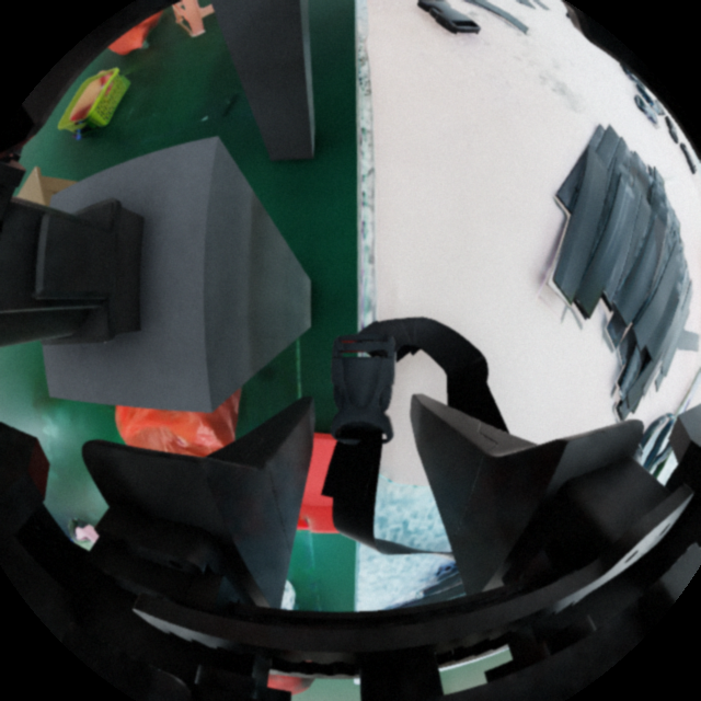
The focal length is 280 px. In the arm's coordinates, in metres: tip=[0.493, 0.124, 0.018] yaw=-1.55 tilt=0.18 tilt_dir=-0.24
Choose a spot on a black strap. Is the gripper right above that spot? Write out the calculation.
Black strap: pixel (635, 287)
Spot straight below the gripper: (360, 401)
Offset right in the picture: about 0.186 m
Offset up in the picture: about 0.060 m
Picture right, in the arm's axes = (cos(yaw), sin(yaw)) = (cos(-1.55), sin(-1.55)) = (0.021, -1.000)
Picture up, in the arm's axes = (-sin(yaw), cos(yaw)) = (1.000, 0.021)
Move = offset right * picture right + offset up * picture up = 0.186 * (0.021, -1.000) + 0.060 * (1.000, 0.021) = (0.064, -0.185) m
Target = tip + move = (0.493, 0.124) + (0.064, -0.185) = (0.557, -0.061) m
Distance to move = sqrt(0.064^2 + (-0.185)^2) = 0.196 m
Lined up (within 0.02 m)? 0.196 >= 0.02, so no
